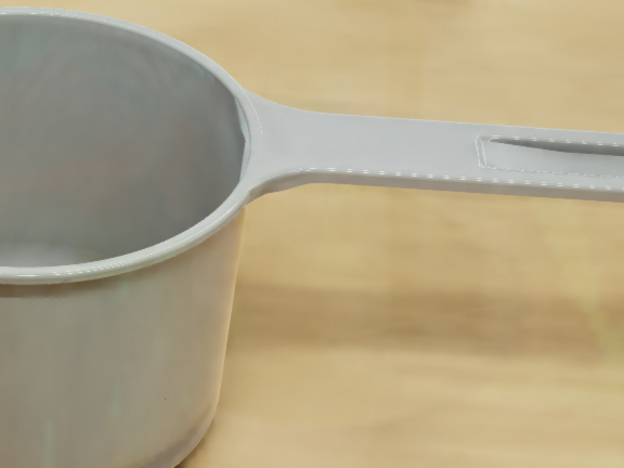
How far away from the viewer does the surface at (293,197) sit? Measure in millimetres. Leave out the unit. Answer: 682
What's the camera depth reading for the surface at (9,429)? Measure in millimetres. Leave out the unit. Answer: 578
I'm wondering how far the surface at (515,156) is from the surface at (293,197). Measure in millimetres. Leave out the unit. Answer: 93
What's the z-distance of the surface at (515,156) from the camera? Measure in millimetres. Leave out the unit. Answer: 598
